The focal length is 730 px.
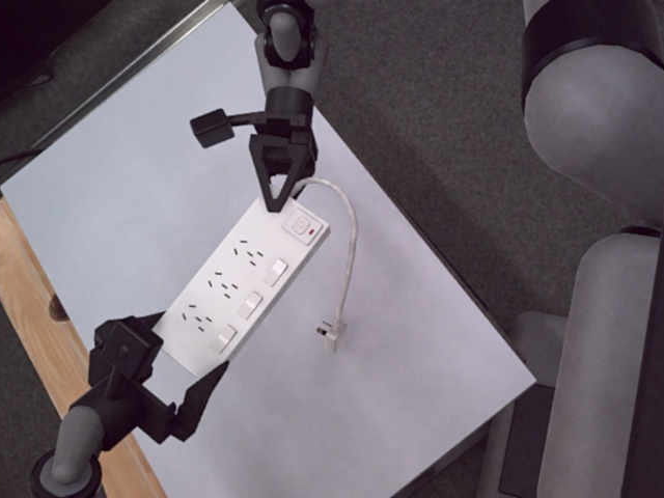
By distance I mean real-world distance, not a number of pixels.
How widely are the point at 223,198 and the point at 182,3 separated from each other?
117.3 centimetres

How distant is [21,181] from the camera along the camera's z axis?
1.260 m

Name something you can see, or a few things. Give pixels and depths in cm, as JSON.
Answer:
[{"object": "white power strip", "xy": [253, 250], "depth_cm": 79.7}, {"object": "white power cord", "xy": [337, 339], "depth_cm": 92.9}]

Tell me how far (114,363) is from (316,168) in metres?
0.523

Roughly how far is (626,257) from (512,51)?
4.609ft

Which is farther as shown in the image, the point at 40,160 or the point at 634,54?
the point at 40,160

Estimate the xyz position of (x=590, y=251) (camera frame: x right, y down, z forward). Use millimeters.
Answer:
(165, 2, 459)

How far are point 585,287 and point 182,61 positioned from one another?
952 millimetres

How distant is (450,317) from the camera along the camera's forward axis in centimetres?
96.6

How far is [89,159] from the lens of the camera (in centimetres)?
123.1

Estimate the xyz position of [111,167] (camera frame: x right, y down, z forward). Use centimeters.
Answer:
(-36.3, -13.4, 121.2)

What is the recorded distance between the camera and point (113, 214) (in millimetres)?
1182

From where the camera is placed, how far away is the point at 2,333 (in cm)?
192.0

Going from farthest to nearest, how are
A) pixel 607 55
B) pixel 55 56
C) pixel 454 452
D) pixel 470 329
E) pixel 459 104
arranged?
pixel 55 56 → pixel 459 104 → pixel 454 452 → pixel 470 329 → pixel 607 55

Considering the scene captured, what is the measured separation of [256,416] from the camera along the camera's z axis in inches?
39.54

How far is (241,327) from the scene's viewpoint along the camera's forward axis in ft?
2.543

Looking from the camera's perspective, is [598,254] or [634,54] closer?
[634,54]

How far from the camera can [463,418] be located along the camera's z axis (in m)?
0.921
